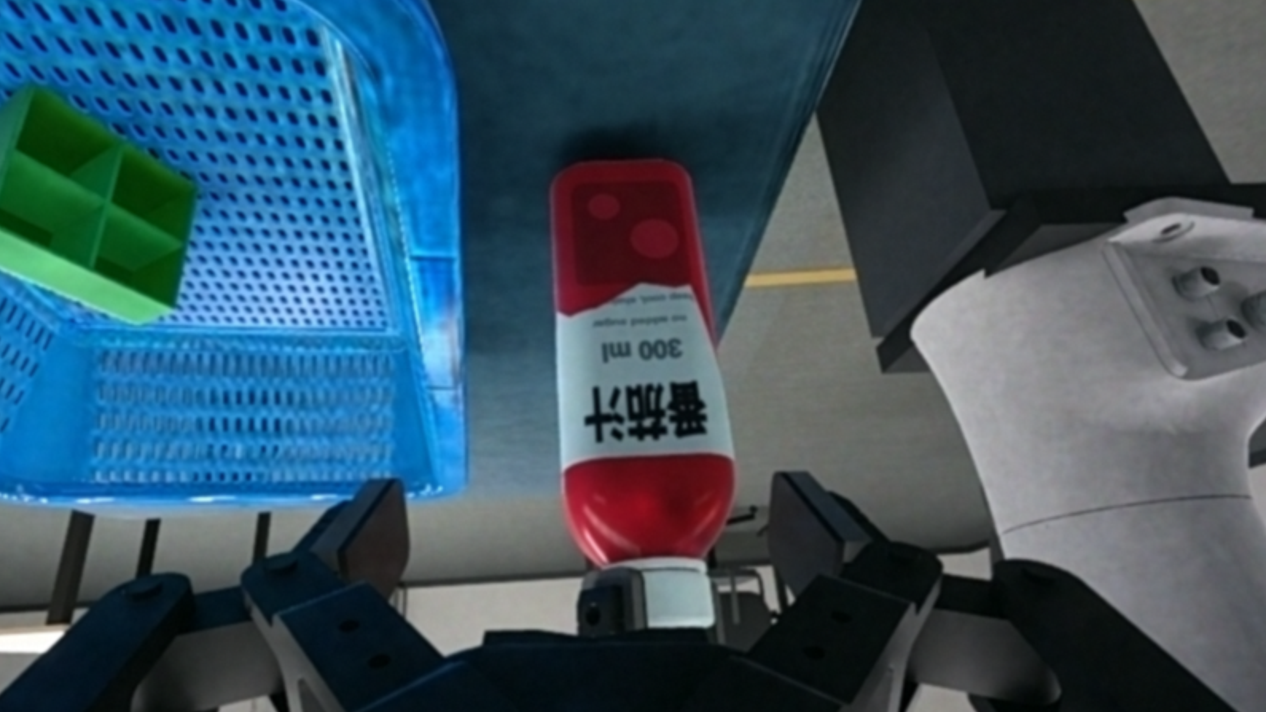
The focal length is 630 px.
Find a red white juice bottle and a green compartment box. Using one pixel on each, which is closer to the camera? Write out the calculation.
Red white juice bottle: pixel (672, 438), depth ≈ 21.3 cm
Green compartment box: pixel (29, 198), depth ≈ 23.5 cm
Comparison: 21.3 < 23.5
Answer: red white juice bottle
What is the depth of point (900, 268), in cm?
42.4
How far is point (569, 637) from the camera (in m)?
0.087
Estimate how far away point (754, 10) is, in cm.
22.2
